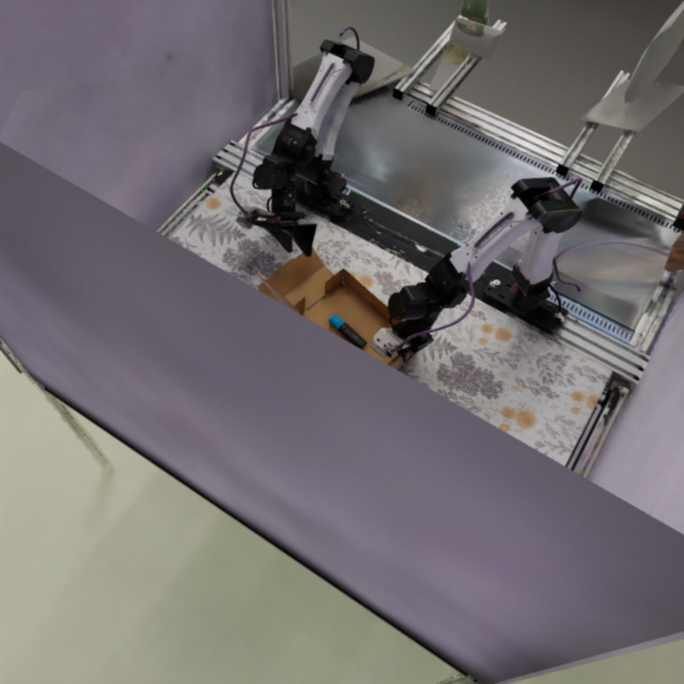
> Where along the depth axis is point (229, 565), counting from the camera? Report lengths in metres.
2.12 meters.
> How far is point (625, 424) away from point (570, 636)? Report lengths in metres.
0.75 meters.
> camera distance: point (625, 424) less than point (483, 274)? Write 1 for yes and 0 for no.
1
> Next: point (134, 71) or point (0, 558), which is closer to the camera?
Point (134, 71).
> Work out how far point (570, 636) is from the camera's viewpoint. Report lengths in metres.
0.81 meters.
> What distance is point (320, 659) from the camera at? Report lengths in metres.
1.99 meters.
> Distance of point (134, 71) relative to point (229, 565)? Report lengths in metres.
1.41 meters.
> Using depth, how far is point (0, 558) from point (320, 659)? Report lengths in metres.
1.01 meters.
